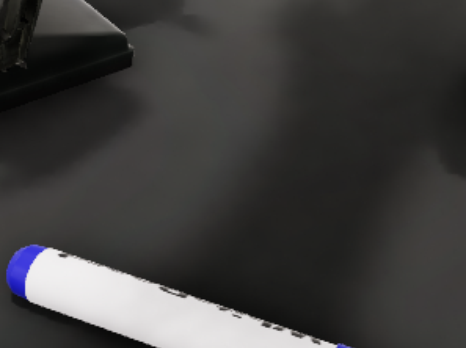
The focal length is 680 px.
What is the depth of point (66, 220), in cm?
23.2
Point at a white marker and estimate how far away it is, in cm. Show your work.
Pixel: (228, 337)
Opposite edges: (159, 347), (178, 291)
Size in pixels = sqrt((178 - 159)^2 + (347 - 291)^2) = 59 px
Actual size ≈ 1.6 cm
Depth = focal length * actual size / size in pixels = 680 * 1.6 / 59 = 18.4 cm
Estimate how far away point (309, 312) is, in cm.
21.5
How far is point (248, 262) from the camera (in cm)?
22.7
